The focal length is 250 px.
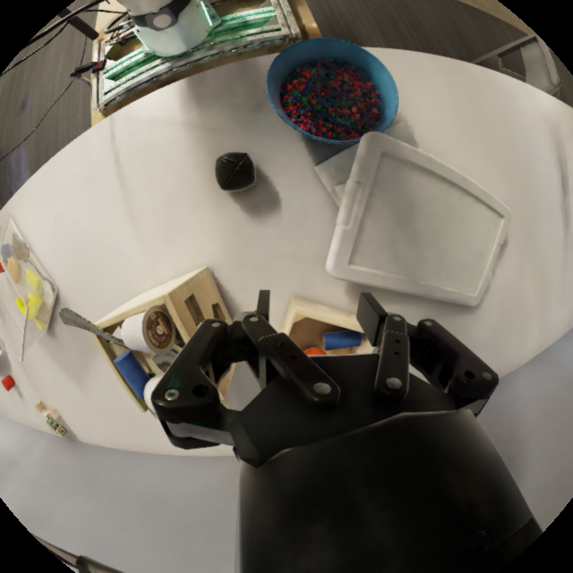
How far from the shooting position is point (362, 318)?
160 millimetres

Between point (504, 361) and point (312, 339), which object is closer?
point (312, 339)

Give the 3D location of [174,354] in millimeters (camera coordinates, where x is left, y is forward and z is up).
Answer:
(131, 257, -79)

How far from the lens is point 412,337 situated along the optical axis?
0.387 ft

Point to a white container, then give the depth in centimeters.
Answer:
[156,325], 21.8 centimeters

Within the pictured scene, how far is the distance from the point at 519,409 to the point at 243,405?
2.104 feet

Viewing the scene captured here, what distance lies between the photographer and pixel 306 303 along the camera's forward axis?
1.178 ft

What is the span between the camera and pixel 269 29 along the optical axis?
0.311 metres

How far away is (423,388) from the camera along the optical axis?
0.258ft

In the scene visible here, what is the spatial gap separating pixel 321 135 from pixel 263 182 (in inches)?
4.18

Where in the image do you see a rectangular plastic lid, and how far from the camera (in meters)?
(393, 173), 0.265 meters

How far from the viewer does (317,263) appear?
0.362 metres

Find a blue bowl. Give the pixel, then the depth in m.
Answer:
(312, 50), 0.229 m

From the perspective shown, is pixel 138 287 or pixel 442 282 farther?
pixel 138 287

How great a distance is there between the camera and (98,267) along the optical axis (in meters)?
0.356

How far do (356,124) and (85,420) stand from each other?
0.941 m

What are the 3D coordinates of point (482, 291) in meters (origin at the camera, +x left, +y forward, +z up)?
(-0.368, 0.358, -0.009)

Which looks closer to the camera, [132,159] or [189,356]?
[189,356]

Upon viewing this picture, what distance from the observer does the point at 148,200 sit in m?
0.330

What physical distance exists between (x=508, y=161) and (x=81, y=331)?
0.966 meters
